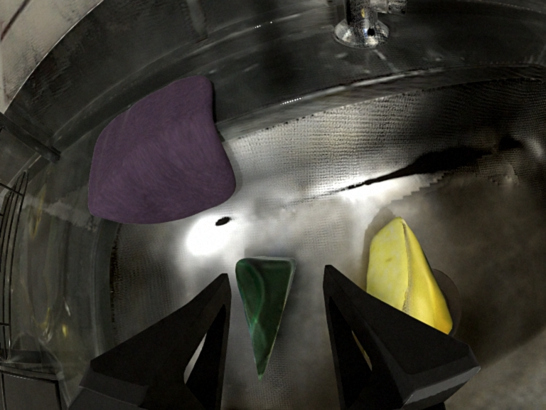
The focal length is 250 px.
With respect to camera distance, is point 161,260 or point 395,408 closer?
point 395,408

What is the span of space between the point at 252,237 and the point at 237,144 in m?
0.107

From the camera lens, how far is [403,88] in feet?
0.521

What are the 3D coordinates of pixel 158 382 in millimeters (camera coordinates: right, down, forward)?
(-25, 39, 40)

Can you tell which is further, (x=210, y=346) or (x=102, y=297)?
(x=102, y=297)

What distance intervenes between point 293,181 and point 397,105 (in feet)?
0.416

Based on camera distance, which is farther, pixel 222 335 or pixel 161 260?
pixel 161 260

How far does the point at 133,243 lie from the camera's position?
214 millimetres

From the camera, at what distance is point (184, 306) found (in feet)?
0.242

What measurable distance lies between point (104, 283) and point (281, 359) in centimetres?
18.0

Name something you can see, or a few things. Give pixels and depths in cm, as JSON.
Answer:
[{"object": "dish rack", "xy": [36, 353], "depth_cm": 14.5}, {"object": "purple cloth", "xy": [162, 182], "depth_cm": 18.7}]

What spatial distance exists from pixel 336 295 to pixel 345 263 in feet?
0.509

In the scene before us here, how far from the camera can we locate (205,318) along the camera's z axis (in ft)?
0.241

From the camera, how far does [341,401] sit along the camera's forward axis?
0.072m

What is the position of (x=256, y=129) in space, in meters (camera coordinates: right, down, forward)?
(-0.013, -0.058, 0.184)

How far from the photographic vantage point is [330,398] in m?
0.184

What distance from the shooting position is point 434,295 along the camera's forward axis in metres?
0.175

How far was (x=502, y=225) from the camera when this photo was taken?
189mm
